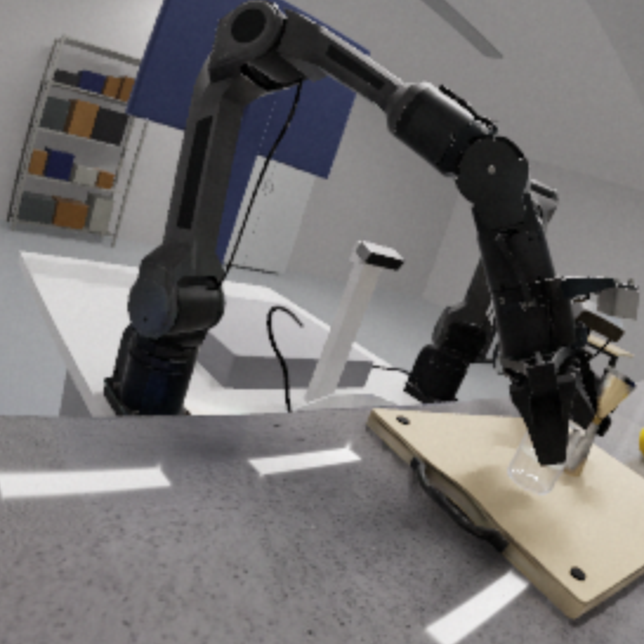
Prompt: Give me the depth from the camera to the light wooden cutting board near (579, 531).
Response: Close to 37.3 cm.

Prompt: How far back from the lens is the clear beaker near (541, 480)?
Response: Depth: 37.7 cm.

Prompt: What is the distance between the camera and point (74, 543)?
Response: I'd say 21.4 cm.

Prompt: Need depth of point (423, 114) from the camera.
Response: About 37.9 cm from the camera.

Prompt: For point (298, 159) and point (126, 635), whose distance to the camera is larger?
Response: Point (298, 159) sits farther back.

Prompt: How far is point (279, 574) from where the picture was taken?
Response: Roughly 25.3 cm from the viewpoint.

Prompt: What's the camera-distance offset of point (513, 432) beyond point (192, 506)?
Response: My estimate is 28.6 cm.

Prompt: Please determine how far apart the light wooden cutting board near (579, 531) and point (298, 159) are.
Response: approx 91.9 cm

